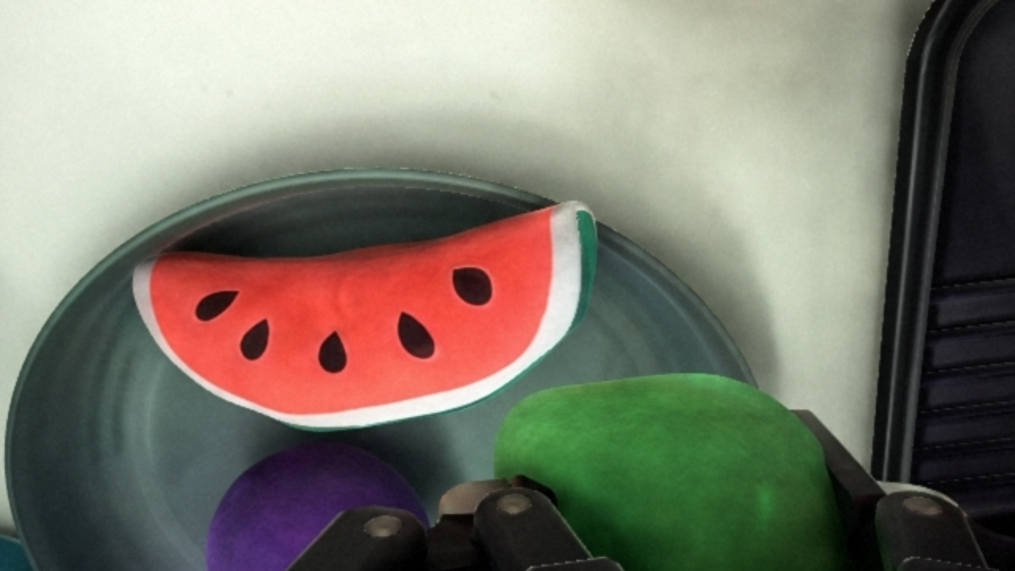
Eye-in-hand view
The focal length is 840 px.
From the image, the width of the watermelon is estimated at 0.05 metres.
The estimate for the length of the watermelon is 0.12 metres.
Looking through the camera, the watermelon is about 0.24 metres away.
